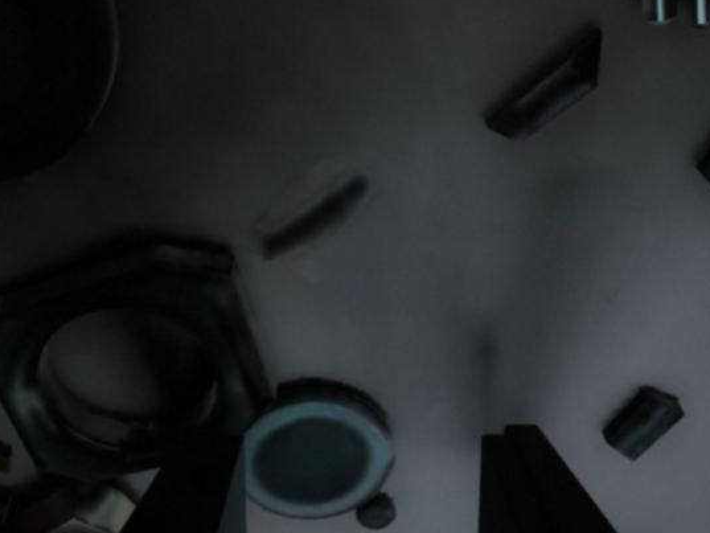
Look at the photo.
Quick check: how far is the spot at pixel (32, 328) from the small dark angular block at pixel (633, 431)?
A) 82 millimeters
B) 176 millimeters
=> A)
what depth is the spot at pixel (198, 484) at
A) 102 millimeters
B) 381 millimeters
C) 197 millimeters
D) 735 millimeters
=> A)
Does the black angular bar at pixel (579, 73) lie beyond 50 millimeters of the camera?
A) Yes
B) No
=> A)
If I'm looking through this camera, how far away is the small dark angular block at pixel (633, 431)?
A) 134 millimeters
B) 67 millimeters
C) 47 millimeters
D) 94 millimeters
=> A)
